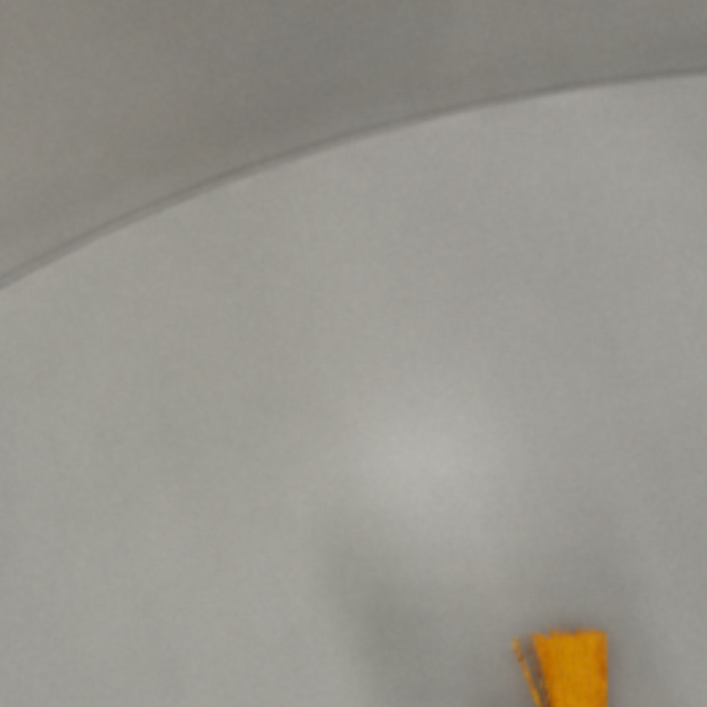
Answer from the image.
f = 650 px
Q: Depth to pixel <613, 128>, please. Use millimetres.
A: 284 mm.
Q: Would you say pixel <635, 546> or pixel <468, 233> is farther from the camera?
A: Pixel <468, 233>.
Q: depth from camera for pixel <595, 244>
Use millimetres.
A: 257 mm.
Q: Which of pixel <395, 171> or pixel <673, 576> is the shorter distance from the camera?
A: Pixel <673, 576>.
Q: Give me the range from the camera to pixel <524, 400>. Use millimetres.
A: 232 mm.
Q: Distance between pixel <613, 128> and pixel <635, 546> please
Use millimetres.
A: 198 mm.
